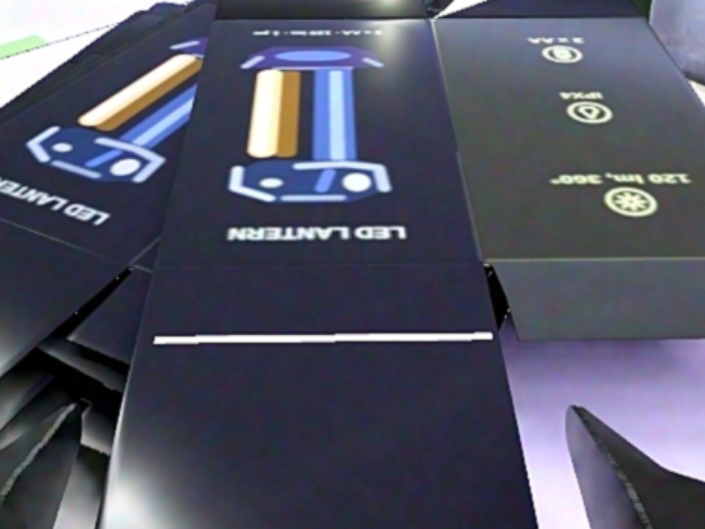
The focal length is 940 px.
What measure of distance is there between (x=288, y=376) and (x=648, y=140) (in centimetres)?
13.2

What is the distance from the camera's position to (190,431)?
175mm

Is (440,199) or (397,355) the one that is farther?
(440,199)

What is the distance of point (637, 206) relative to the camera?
0.766 ft

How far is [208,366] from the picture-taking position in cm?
18.9

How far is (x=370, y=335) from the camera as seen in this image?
19.6 centimetres

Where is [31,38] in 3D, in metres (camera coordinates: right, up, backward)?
(-0.136, 0.095, -0.393)

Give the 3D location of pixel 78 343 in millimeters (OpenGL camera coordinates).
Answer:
(-58, -17, -197)

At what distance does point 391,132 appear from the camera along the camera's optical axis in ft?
0.86

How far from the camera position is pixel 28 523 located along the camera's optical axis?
14.2 centimetres

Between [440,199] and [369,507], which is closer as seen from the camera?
[369,507]

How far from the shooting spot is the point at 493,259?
216 millimetres

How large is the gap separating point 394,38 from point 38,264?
14.8cm

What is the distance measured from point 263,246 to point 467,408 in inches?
2.62

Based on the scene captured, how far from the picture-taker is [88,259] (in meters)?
0.22

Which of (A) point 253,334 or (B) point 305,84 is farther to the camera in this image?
(B) point 305,84

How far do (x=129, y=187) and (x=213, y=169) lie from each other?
0.02 meters

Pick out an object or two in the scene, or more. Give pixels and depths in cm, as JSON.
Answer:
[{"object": "black carton", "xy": [366, 496], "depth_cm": 16.5}]
